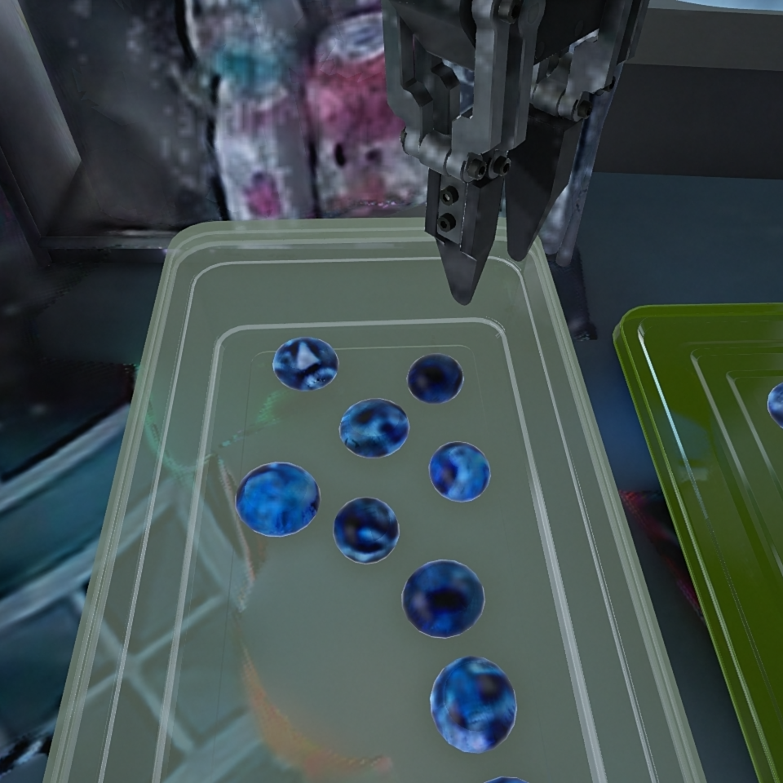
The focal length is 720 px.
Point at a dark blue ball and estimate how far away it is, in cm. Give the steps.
Location: (444, 373)
Opposite edges: (406, 378), (463, 378)
Span in pixels = 463 - 406 = 57 px
True span ≈ 2.5 cm
Distance = focal length * true span / span in pixels = 720 * 2.5 / 57 = 31.6 cm
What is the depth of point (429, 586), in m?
0.24
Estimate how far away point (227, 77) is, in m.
0.33
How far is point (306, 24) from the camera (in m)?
0.33
